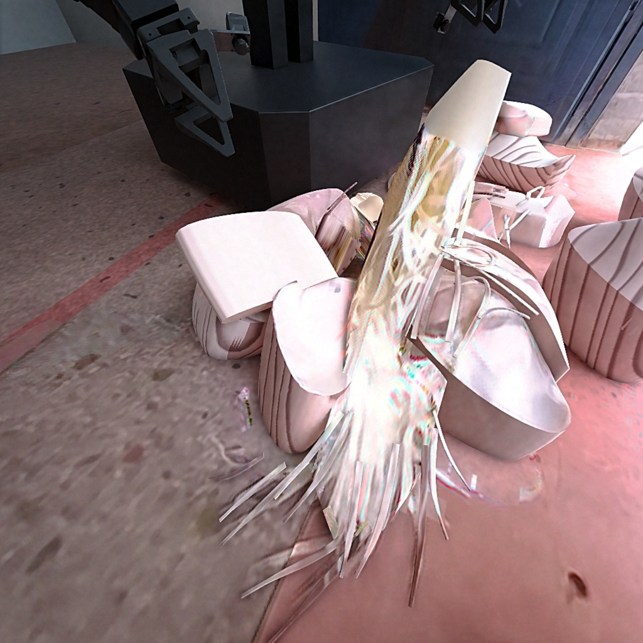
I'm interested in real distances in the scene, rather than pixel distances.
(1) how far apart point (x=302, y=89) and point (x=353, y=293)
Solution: Somewhere around 46.6 centimetres.
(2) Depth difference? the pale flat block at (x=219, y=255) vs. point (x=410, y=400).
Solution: Just about 5.7 centimetres.
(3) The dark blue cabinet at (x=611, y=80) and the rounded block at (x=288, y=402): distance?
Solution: Around 133.7 centimetres, point to point.
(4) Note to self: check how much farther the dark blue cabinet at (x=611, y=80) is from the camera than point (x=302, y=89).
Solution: 27.9 centimetres more distance.
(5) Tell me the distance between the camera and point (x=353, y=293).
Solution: Estimated at 39.9 centimetres.
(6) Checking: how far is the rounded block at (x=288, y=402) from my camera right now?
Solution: 33.2 centimetres.
